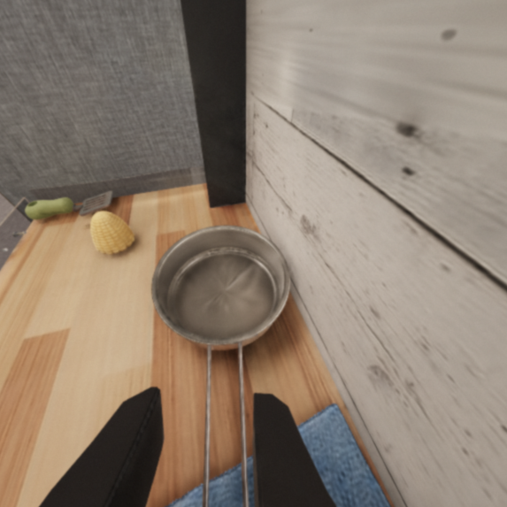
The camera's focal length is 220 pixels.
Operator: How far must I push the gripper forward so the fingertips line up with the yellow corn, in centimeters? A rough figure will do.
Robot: Approximately 13 cm.
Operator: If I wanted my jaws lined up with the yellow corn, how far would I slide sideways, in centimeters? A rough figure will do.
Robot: Left 11 cm.
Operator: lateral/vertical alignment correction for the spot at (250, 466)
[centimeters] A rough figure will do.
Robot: Right 2 cm, down 5 cm.
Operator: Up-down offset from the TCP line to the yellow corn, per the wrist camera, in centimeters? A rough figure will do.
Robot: Up 5 cm.
